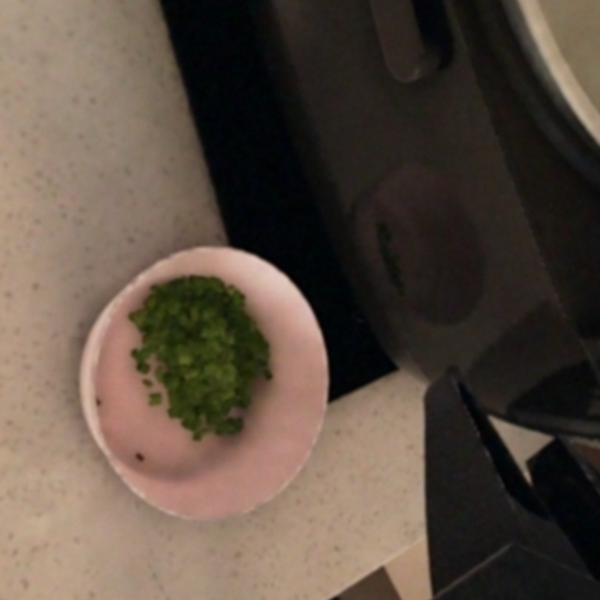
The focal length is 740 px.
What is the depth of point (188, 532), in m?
0.363
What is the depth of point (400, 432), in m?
0.436
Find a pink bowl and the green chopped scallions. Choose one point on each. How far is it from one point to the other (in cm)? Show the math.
Pink bowl: at (235, 487), depth ≈ 34.3 cm
Green chopped scallions: at (215, 366), depth ≈ 35.9 cm
Difference in the image plane ≈ 5.5 cm
Depth difference = 35.9 - 34.3 = 1.6 cm
Distance = sqrt(difference in the image plane^2 + depth difference^2) = sqrt(5.5^2 + 1.6^2) = 5.7 cm
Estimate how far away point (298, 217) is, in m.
0.406
